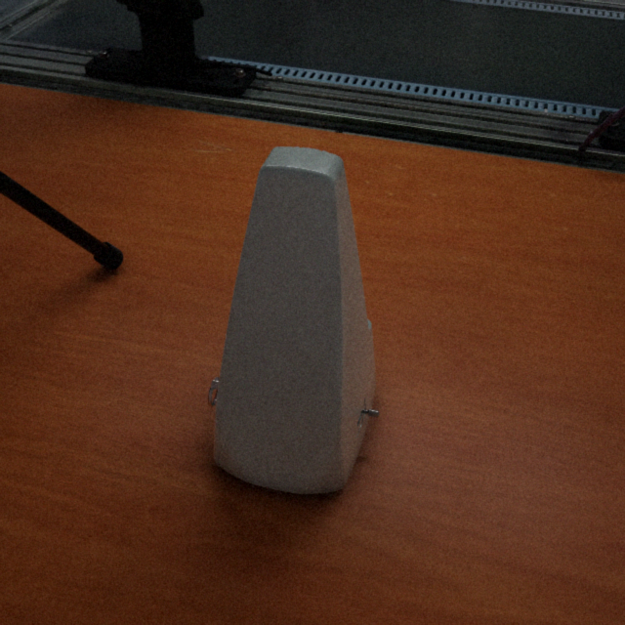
Question: Please report the distance between the lens and point [588, 589]. (Unit: cm) Tell me briefly.
Answer: Around 43.1 centimeters.

Question: Quick one: point [589, 366] or point [443, 558], which is farther out from the camera? Tell me briefly.
Answer: It's point [589, 366].

Question: Checking: how far is point [468, 20] from my camera right now (cm)? Tell me briefly.
Answer: Its depth is about 117.1 centimeters.

Question: Okay, point [166, 249] versus point [574, 578]: which one's closer to the camera? Tell me briefly.
Answer: Should be point [574, 578].

